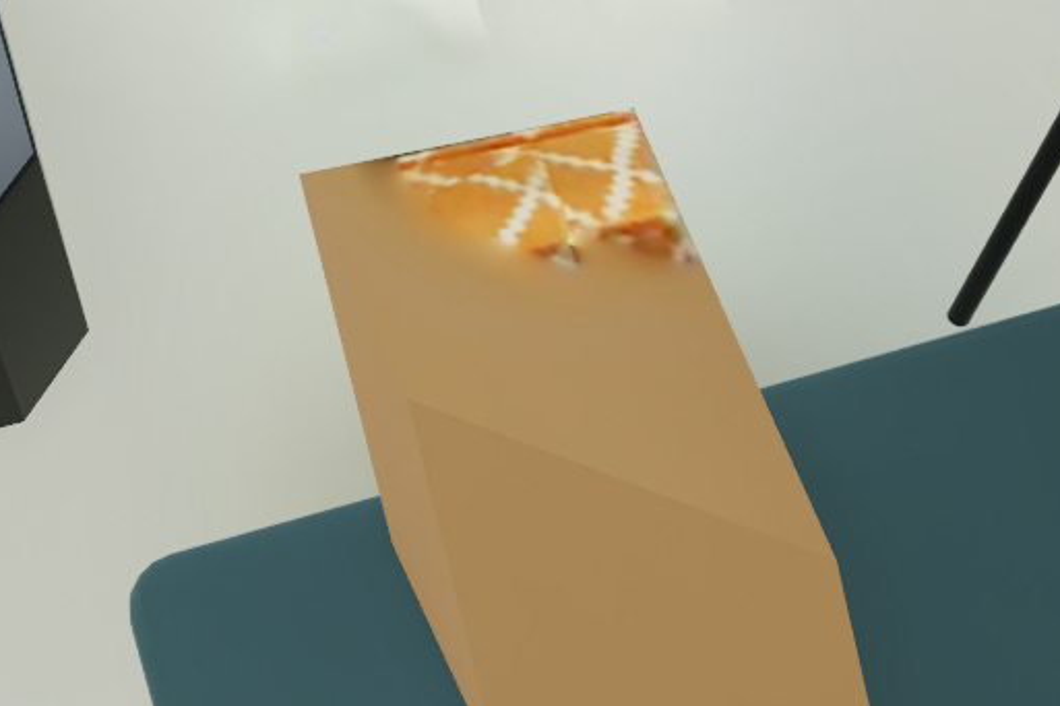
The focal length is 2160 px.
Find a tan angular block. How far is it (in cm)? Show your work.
Position in the image: (680, 510)
Endpoints: (438, 643), (801, 481)
Apparent size = √((801 − 438)² + (643 − 481)²) = 398 px
True size ≈ 20.0 cm
Distance from the camera = focal length × true size / apparent size = 2160 × 20.0 / 398 = 108.5 cm
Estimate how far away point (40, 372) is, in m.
1.532
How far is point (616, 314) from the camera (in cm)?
105.6
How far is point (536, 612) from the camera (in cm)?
103.9
